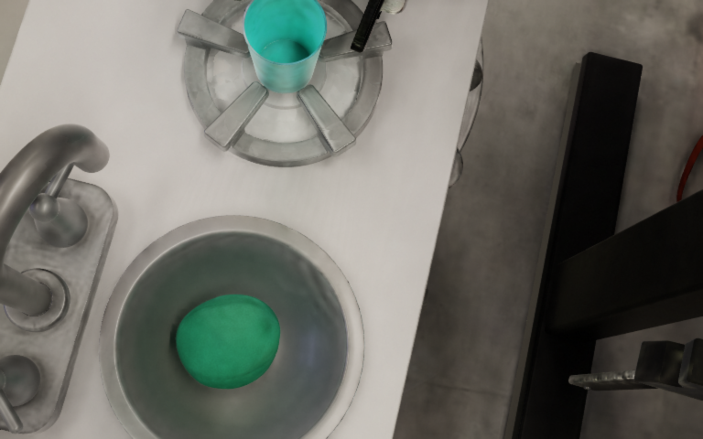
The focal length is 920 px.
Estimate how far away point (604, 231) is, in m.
1.041
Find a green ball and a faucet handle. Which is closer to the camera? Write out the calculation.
Green ball: at (246, 328), depth ~ 58.4 cm
Faucet handle: at (20, 381), depth ~ 52.4 cm
Comparison: 52.4 < 58.4
Answer: faucet handle
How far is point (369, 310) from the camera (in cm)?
58.8
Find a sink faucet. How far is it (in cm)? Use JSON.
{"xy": [43, 155], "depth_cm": 43.0}
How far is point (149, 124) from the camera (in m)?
0.602
